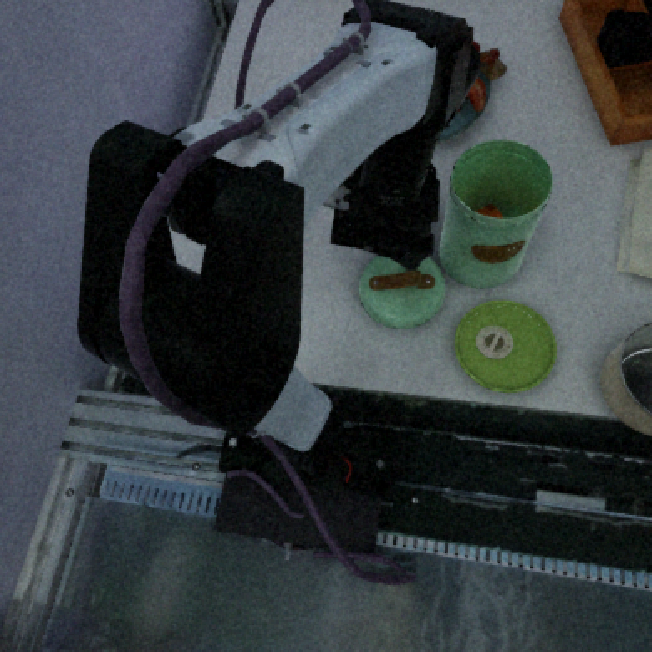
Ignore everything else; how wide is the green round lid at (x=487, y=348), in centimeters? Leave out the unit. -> 11.7
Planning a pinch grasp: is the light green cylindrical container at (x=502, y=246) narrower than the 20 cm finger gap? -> Yes
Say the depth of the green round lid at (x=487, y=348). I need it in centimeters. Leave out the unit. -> 62.8
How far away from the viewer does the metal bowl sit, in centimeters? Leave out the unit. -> 59.8
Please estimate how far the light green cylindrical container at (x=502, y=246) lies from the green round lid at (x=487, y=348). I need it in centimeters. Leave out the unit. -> 12.7
